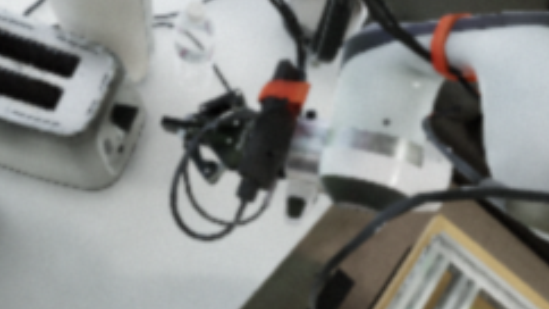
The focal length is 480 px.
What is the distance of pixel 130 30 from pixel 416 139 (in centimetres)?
45.3

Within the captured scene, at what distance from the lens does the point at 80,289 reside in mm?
717

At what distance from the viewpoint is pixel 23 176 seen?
76.0 cm

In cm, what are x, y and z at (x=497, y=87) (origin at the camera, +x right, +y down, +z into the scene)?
(13.2, -3.9, 27.6)

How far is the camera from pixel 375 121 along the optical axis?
1.387 ft

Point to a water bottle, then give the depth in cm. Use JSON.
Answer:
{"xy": [196, 76], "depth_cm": 80.5}

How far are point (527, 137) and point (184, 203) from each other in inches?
24.40

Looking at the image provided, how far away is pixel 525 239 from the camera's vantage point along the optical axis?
1.664 metres

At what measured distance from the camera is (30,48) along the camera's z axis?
2.202ft

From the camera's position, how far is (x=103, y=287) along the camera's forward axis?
0.723 meters

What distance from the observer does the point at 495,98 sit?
0.274 m

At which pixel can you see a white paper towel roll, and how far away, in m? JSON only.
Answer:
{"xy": [105, 1], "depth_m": 0.611}

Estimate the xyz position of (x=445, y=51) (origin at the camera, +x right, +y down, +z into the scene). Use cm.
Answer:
(12.9, -7.7, 35.5)

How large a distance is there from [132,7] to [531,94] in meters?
0.551

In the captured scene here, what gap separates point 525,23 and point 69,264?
0.678m

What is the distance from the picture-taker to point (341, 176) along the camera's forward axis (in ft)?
1.399
